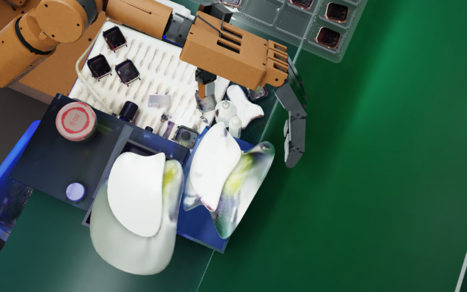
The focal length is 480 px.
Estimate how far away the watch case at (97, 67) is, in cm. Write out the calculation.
Real size ≈ 3.7 cm
Edge pixels: (90, 71), (108, 63)
Size in the image = √((108 − 90)² + (71 − 63)²) = 20 px
Depth = focal length × real size / size in the image = 480 × 3.7 / 20 = 88.8 cm
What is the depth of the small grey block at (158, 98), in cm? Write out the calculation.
Real size ≈ 4.5 cm
Edge pixels: (148, 98), (172, 99)
Size in the image = √((172 − 148)² + (99 − 98)²) = 24 px
Depth = focal length × real size / size in the image = 480 × 4.5 / 24 = 90.0 cm
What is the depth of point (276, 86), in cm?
73.4
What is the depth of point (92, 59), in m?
0.93
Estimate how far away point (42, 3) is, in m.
0.62
